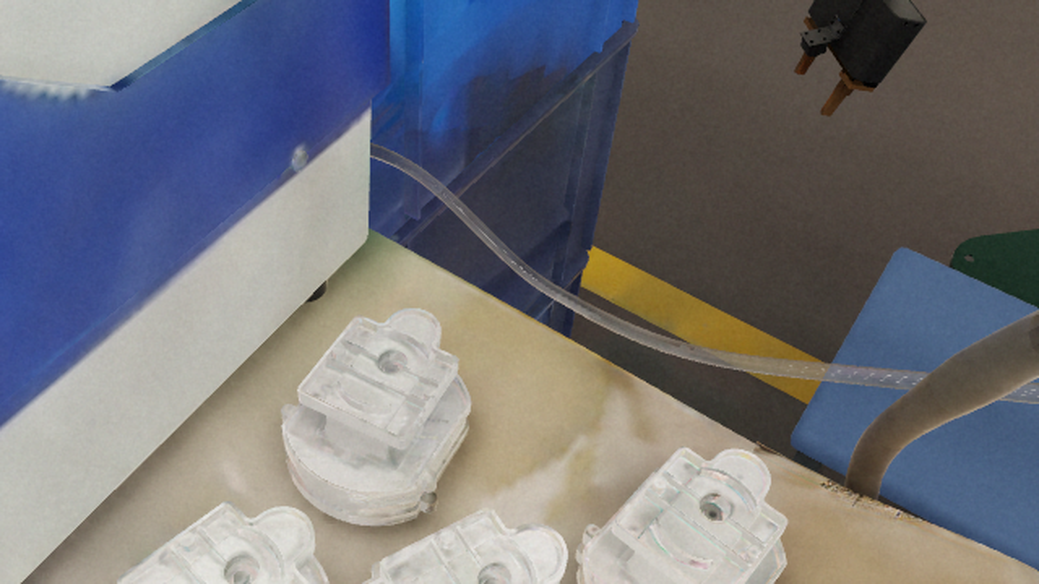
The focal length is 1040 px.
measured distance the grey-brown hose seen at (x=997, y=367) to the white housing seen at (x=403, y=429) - 196 mm.
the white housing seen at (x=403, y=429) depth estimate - 367 mm.
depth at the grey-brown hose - 257 mm.
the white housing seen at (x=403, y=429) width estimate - 71 mm.
